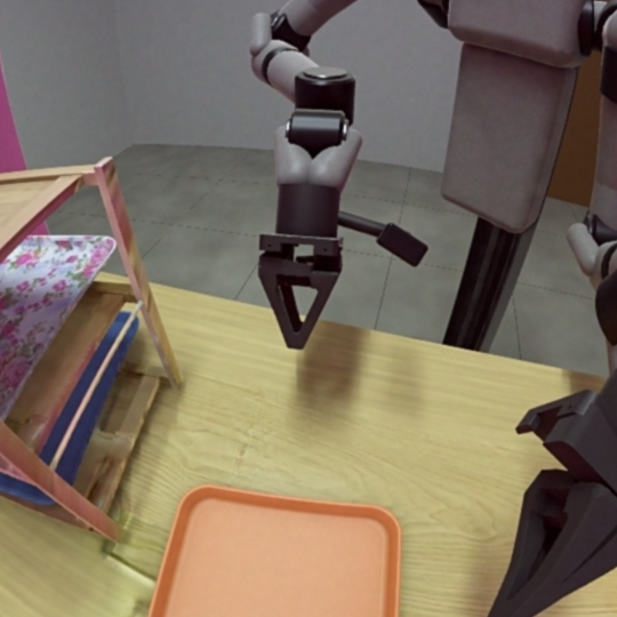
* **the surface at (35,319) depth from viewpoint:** 0.4 meters
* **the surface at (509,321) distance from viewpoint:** 1.7 meters
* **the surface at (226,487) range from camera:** 0.4 meters
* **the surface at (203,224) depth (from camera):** 2.2 meters
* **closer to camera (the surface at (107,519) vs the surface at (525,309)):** The surface at (107,519)
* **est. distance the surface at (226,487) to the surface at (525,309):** 1.7 meters
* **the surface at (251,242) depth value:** 2.1 meters
